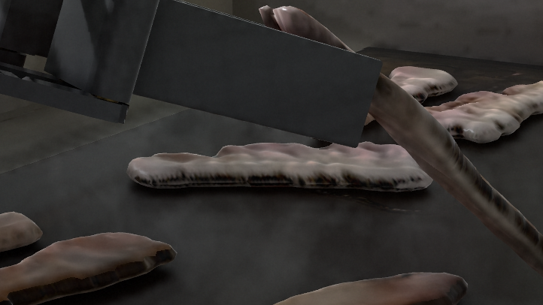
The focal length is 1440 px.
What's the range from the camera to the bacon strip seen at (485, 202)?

422 mm

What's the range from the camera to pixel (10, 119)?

783 mm

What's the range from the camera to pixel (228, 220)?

581 mm

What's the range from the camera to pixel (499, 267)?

525 mm

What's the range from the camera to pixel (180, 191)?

621 mm

